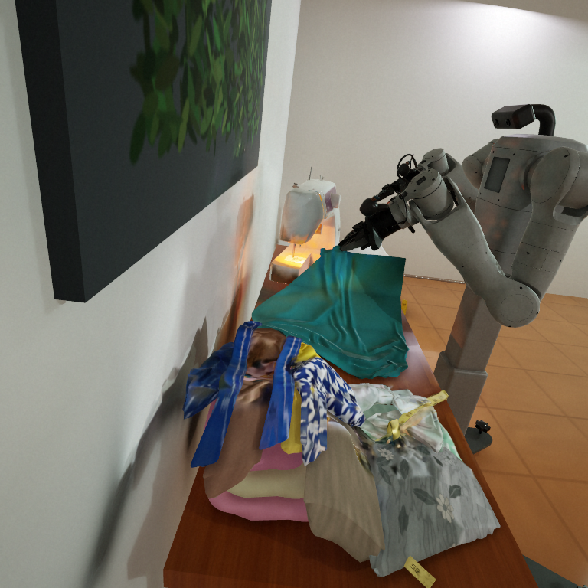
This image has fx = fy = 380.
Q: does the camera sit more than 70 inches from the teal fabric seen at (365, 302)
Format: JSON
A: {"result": false}
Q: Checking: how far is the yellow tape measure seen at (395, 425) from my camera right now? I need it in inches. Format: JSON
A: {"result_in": 24.1}
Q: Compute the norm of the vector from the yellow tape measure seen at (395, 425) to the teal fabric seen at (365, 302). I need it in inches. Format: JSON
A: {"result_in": 18.3}
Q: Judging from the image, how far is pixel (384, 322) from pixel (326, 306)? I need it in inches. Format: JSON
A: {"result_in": 6.2}
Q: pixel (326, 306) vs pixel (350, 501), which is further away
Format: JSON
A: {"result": "pixel (326, 306)"}
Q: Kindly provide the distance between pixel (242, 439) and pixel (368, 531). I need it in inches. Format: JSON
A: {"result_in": 6.8}
